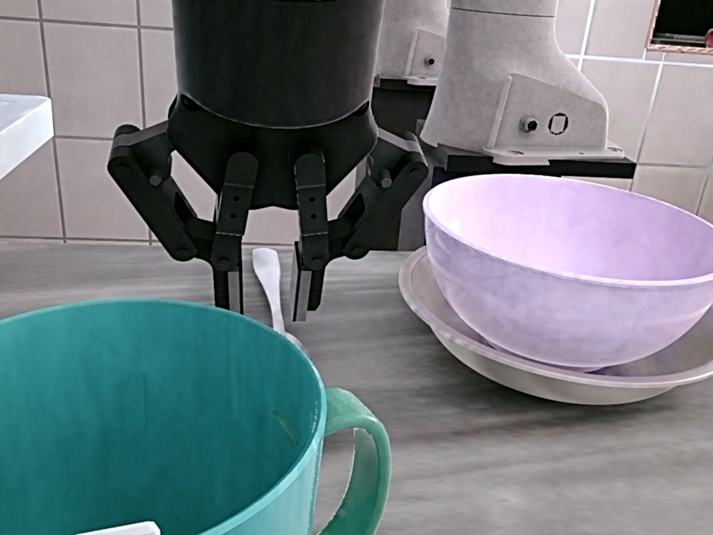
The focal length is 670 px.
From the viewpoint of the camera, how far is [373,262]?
452 mm

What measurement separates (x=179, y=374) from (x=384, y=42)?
1076mm

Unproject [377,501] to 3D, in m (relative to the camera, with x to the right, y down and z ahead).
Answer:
(0.006, 0.061, 0.175)

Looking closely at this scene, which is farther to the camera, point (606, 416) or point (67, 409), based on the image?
point (606, 416)

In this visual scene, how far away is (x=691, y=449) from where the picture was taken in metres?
0.29

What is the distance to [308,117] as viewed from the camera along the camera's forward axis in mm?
234

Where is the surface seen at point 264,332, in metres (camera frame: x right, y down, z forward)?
(-0.022, 0.015, 0.158)

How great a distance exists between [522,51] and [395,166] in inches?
17.66

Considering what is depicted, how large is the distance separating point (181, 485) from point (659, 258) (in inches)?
11.58

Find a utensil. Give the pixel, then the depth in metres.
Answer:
(269, 260), 0.437 metres

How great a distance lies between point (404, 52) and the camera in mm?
1138

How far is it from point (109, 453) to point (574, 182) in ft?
1.03

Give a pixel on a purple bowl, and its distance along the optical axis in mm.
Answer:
[622, 262], 391 mm

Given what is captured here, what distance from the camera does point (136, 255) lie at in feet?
1.43

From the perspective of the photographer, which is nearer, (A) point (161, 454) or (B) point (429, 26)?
(A) point (161, 454)

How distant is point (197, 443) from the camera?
18.0 centimetres

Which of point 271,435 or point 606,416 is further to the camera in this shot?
point 606,416

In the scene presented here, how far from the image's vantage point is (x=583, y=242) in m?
0.41

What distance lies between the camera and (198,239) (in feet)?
0.98
